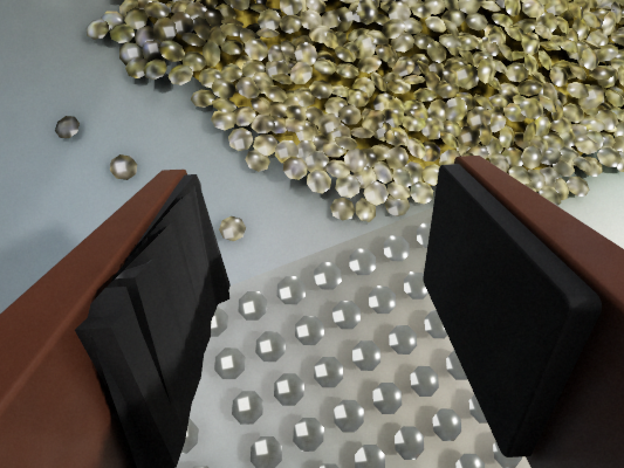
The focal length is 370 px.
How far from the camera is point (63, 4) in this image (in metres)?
0.205

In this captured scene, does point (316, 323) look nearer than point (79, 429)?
No

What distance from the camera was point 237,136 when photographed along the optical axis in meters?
0.188

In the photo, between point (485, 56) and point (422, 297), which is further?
point (485, 56)

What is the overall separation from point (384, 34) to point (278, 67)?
61mm

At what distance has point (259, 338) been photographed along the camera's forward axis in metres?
0.164

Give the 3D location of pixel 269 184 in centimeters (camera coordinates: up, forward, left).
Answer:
(2.6, 19.0, 2.2)

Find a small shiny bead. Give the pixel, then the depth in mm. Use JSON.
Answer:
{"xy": [121, 170], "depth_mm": 179}

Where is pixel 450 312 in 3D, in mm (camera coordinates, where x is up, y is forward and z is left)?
(-13, 60, -23)

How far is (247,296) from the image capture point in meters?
0.167

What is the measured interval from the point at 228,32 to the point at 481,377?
204 millimetres

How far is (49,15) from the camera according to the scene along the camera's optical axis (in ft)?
0.663

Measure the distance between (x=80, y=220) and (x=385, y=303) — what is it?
0.151 m

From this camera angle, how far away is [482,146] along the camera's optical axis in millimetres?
201

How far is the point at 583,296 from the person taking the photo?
1.28 inches

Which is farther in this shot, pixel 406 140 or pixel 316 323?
pixel 406 140

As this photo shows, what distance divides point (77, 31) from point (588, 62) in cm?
28.7

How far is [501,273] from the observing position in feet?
0.142
